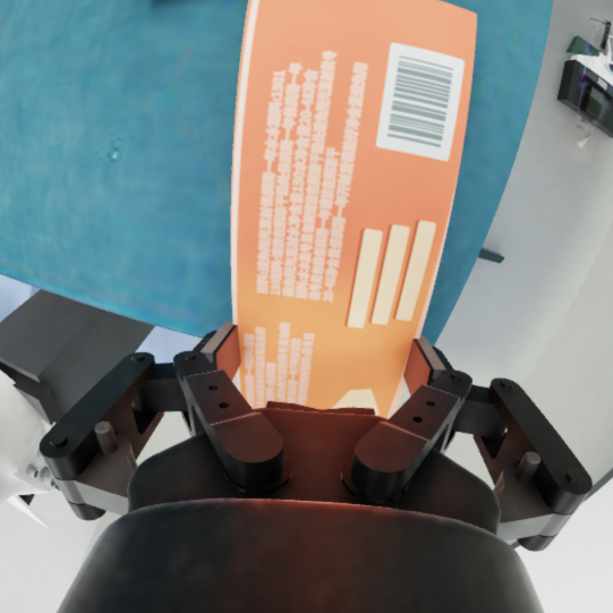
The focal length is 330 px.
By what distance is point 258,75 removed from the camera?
0.093 meters

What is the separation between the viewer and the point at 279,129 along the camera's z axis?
10.2 cm

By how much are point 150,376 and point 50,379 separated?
0.336 meters

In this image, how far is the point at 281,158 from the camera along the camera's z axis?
0.108m

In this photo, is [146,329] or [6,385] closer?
[6,385]

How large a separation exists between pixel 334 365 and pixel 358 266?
0.167ft

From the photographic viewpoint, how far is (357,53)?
0.086 m

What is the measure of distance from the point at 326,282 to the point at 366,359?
0.142ft

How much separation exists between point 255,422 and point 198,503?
38 millimetres

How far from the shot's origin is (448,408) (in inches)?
3.06

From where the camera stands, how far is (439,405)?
79 mm

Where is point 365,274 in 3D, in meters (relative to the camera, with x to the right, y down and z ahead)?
(0.023, -0.013, 0.127)

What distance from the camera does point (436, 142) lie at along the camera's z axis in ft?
0.322

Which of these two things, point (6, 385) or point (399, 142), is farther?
point (6, 385)

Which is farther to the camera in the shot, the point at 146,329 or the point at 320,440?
the point at 146,329

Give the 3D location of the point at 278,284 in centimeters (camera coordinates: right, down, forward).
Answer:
(-1.2, -0.9, 13.3)

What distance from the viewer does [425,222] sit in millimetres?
114
